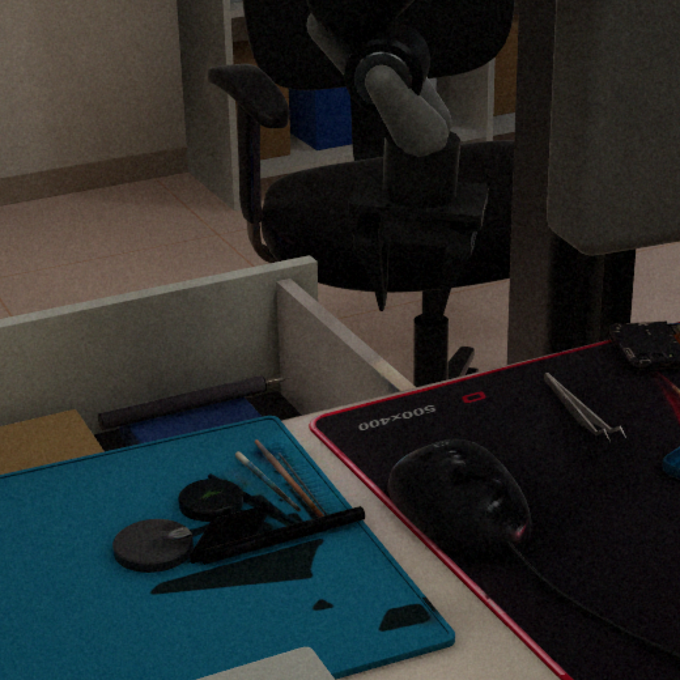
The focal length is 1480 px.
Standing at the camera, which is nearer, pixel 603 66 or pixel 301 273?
pixel 603 66

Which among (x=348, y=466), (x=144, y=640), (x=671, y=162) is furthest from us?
(x=671, y=162)

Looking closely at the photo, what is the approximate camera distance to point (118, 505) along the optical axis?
1004mm

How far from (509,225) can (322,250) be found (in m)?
0.277

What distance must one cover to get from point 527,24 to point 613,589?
77.6 cm

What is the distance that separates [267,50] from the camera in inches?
94.54

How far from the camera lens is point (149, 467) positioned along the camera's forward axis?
3.441 feet

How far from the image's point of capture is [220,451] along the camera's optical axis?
3.501 feet

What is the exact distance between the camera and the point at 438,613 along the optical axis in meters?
0.886

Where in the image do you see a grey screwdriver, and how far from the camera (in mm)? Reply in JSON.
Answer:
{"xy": [179, 400], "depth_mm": 1389}

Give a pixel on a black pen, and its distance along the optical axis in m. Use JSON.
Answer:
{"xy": [280, 532], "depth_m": 0.954}

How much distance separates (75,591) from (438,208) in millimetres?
406

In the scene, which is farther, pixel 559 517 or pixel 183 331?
pixel 183 331

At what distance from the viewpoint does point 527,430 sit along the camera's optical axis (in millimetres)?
1089

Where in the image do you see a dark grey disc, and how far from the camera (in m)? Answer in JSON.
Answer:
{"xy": [153, 540], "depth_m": 0.951}

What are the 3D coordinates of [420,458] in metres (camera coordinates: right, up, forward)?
(0.053, -0.079, 0.986)

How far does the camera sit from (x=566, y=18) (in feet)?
4.495

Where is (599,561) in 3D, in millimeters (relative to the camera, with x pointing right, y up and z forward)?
(163, -140, 938)

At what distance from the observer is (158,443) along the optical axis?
107.9 centimetres

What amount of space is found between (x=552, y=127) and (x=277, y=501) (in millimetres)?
585
